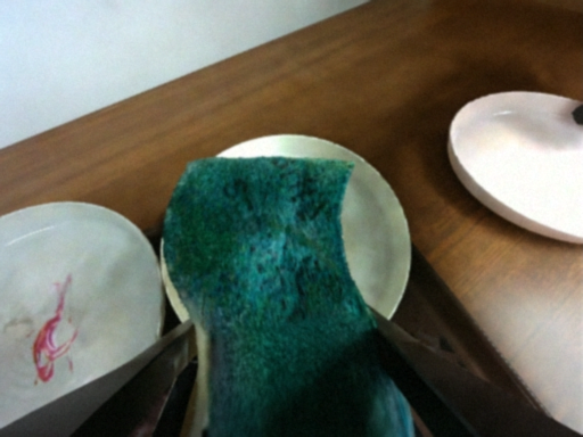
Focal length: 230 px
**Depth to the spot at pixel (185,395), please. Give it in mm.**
73 millimetres.

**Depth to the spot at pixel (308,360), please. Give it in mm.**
66 millimetres.

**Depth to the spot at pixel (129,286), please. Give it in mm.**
178 millimetres.

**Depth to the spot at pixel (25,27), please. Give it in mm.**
243 millimetres.

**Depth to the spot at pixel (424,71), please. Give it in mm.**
332 millimetres.

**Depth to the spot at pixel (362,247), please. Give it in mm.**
190 millimetres.

